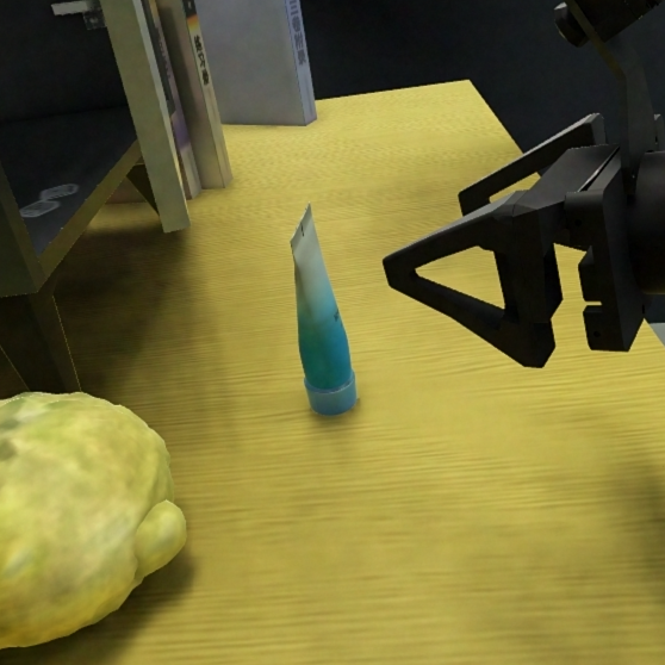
Assess if point column 150, row 129 is at a larger distance from the camera than point column 654, row 625. Answer in JSON.
Answer: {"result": true}
Give me the depth of point column 538, row 396. In centimeters, please. Answer in JSON.
Answer: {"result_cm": 45.6}
Tell me the distance from the viewpoint to point column 143, row 604. In centimeters, please. Answer in JSON.
Answer: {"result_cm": 36.8}
Find the distance between point column 122, row 73 and the camera. In centimeters, please. Answer in JSON.
Answer: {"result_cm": 37.1}
Does point column 218, row 76 lie beyond 70 cm of the camera? Answer in JSON.
Answer: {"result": true}
How far is point column 386, row 221 from where the picture was taken? In centimeters, please. Answer in JSON.
Answer: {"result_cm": 71.6}
distance from point column 654, row 625 to point column 122, row 73? In centimeters, please. Answer in JSON.
Answer: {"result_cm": 37.1}
